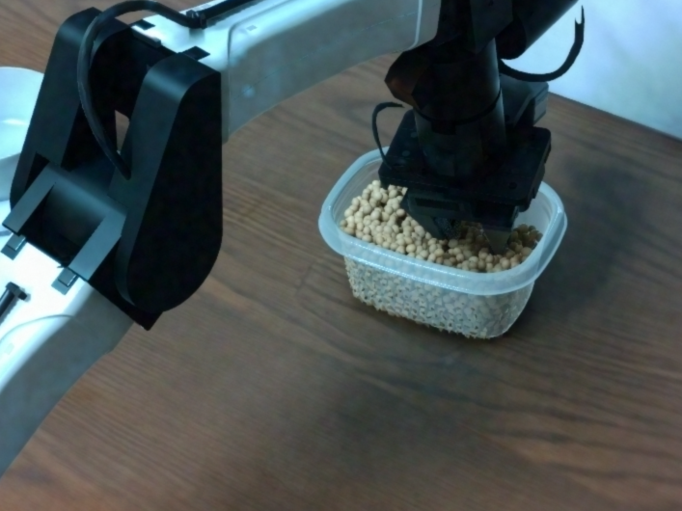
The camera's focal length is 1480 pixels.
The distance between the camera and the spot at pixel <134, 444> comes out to 973 mm.
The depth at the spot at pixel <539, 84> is 1016 mm.
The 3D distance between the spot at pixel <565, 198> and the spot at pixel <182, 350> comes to 319 mm.
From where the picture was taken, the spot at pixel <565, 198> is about 1135 mm away.
